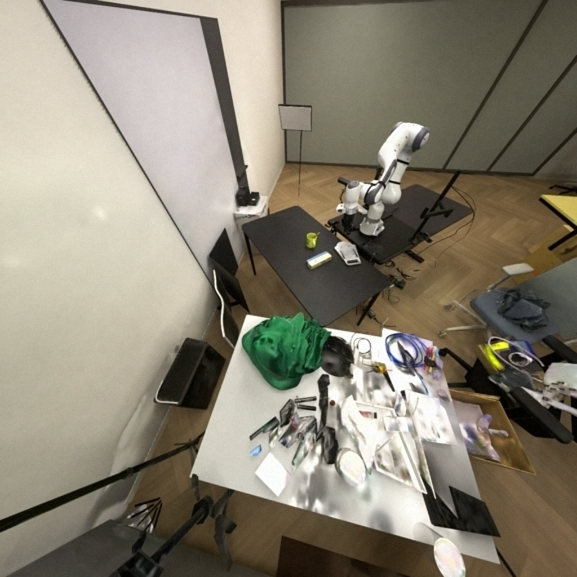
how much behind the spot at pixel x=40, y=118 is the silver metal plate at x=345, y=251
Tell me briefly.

90.1 centimetres behind.

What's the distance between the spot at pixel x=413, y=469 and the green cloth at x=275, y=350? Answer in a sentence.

They're about 77.5 centimetres apart.

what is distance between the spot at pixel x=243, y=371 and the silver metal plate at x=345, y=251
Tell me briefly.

Approximately 119.9 centimetres.

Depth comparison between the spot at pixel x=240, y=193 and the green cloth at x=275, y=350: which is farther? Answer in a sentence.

The spot at pixel x=240, y=193 is the more distant one.

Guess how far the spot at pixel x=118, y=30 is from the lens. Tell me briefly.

About 81.9 centimetres.

